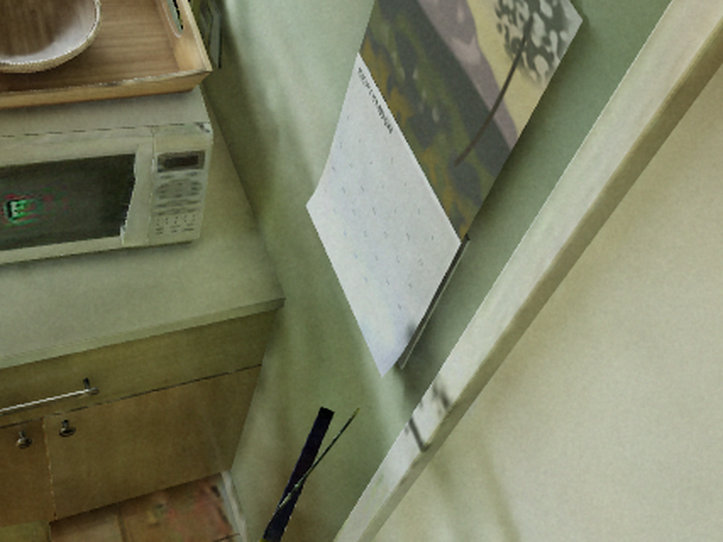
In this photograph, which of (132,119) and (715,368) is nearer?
(715,368)

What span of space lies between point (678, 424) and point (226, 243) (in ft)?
3.46

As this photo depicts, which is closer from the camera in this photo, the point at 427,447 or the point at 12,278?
the point at 427,447

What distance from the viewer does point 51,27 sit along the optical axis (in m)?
1.40

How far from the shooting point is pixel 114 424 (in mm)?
1774

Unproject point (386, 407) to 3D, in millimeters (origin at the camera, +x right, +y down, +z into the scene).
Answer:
(36, 194, 1264)

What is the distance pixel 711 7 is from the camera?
1.921 feet

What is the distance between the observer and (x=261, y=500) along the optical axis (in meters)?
2.06

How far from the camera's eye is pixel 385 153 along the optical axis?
1.08m

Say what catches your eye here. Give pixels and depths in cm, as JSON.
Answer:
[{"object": "white microwave", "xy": [87, 160], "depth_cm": 134.2}]

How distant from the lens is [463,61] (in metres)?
0.89

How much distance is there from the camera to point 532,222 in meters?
0.85

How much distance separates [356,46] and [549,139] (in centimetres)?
41.5

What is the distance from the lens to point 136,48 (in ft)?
4.70

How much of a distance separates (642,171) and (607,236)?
7.6 cm

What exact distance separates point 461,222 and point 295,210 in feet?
1.85

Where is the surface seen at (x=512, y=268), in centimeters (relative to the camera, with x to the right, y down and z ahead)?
(14.8, -0.3, 86.9)

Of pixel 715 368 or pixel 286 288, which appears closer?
pixel 715 368
